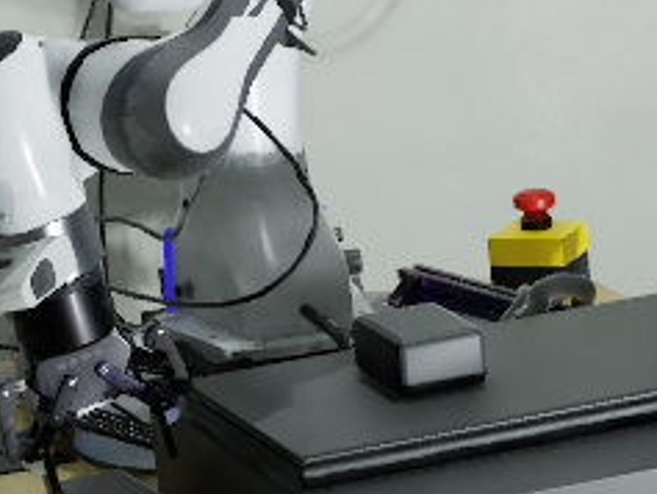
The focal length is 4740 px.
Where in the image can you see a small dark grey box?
[414, 364]

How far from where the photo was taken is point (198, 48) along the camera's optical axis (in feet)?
11.268

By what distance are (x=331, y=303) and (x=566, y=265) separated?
0.304 m

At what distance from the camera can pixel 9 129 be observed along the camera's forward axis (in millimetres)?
3432

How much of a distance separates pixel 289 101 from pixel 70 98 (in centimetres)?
57.6

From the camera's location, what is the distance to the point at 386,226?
4911 mm

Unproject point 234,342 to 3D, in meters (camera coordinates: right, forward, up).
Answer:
(-0.079, 3.979, -0.080)

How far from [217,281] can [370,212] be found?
3.006 ft

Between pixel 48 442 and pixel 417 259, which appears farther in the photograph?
pixel 417 259

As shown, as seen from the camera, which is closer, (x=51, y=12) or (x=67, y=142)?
(x=67, y=142)

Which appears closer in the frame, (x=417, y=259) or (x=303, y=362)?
(x=303, y=362)

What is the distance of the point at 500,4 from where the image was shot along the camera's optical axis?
4877 millimetres

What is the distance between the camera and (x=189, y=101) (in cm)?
341.7

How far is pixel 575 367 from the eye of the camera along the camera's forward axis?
11.684ft

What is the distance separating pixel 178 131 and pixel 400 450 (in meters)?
0.280

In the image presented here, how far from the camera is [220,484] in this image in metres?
3.558

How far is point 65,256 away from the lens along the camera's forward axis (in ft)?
11.349

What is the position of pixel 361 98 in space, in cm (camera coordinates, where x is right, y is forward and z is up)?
(3.4, 487.7, 15.3)
